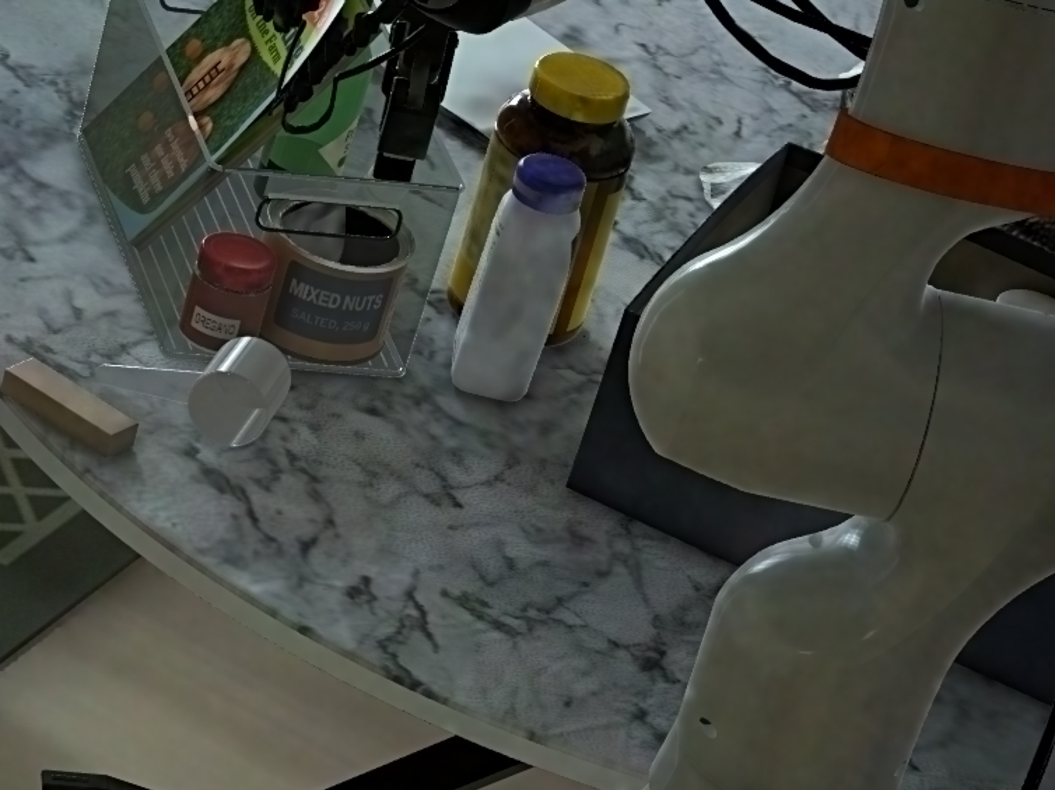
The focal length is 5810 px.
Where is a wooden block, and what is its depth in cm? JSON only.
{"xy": [31, 390], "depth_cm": 313.6}
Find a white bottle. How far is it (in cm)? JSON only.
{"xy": [498, 285], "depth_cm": 323.6}
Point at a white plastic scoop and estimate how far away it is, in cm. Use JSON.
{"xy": [218, 413], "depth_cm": 315.2}
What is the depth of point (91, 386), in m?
3.180
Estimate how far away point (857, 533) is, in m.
2.709
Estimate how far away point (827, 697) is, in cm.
266.9
